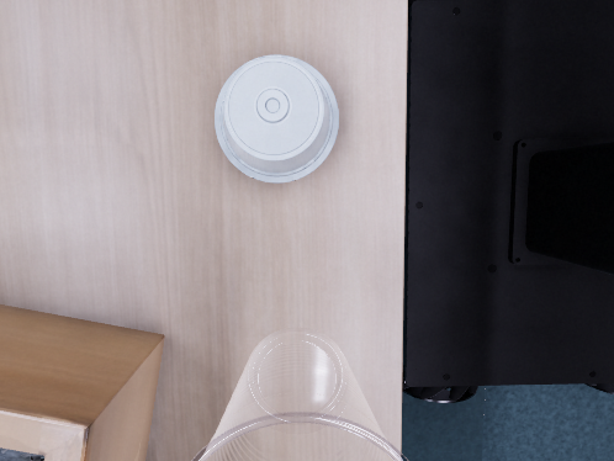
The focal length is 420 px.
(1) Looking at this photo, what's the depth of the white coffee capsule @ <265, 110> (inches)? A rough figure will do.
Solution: The range from the camera to the white coffee capsule @ <265, 110> is 6 in.
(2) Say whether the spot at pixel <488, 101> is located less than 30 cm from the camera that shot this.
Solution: No.
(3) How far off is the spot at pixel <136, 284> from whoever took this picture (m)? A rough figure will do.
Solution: From the lens, the spot at pixel <136, 284> is about 0.19 m away.
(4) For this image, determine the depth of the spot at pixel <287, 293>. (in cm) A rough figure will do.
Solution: Measured from the camera, the spot at pixel <287, 293> is 19 cm away.
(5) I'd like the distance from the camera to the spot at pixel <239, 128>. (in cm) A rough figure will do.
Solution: Along the camera's viewing axis, the spot at pixel <239, 128> is 15 cm out.
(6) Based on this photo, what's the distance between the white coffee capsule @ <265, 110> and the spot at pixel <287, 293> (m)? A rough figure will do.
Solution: The actual distance between the white coffee capsule @ <265, 110> and the spot at pixel <287, 293> is close to 0.09 m.
